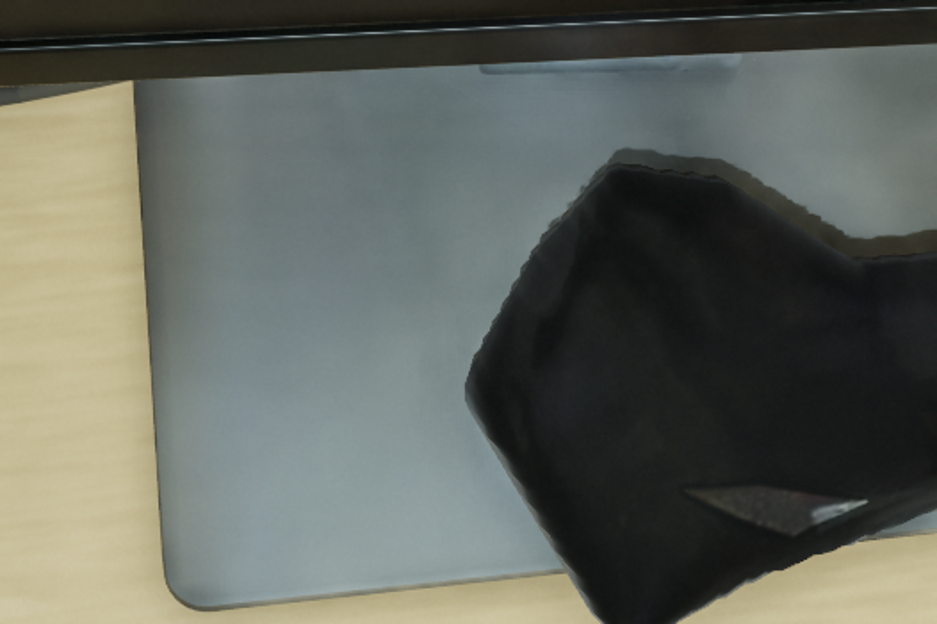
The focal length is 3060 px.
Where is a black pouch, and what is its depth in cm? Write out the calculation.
Location: (729, 344)
Opposite edges: (722, 178), (862, 538)
Span in pixels = √((862 - 722)² + (538 - 178)²) = 386 px
Actual span ≈ 9.5 cm
Depth = focal length × actual span / span in pixels = 3060 × 9.5 / 386 = 75.3 cm
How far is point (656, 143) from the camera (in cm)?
81.4
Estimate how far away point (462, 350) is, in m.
0.793
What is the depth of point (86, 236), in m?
0.811
